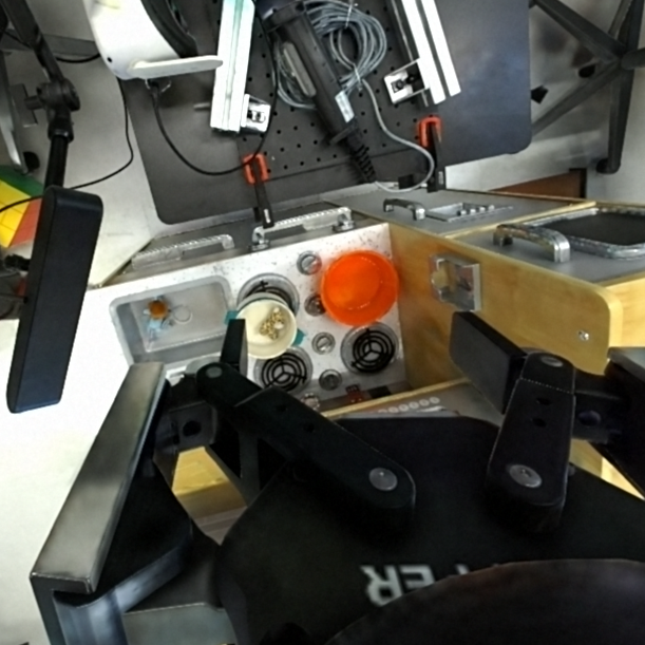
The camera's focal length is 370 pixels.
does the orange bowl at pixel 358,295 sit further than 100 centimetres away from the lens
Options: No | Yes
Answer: No
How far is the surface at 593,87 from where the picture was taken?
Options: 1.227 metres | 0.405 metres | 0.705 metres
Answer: 1.227 metres
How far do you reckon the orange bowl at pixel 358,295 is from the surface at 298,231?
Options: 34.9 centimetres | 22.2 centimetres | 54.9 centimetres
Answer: 22.2 centimetres
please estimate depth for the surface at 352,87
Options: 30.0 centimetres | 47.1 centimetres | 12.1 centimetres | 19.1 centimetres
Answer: 47.1 centimetres
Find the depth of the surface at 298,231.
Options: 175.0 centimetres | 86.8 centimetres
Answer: 86.8 centimetres
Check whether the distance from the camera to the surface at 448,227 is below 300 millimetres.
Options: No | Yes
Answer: No
